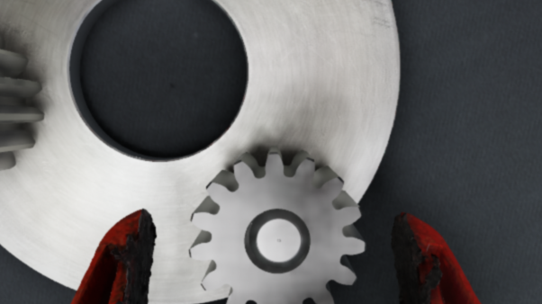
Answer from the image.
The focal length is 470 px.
What depth would a depth sensor at the camera report for the silver planetary gear @ (296, 281) (cm)? A rough figure will do. Leave out the unit.
11
What depth would a depth sensor at the camera report for the surface at (297, 180) (cm)? A rough figure will do. Leave out the unit.
11
What depth would a depth sensor at the camera report for the surface at (366, 258) (cm)? A rough figure will do. Leave out the unit.
15
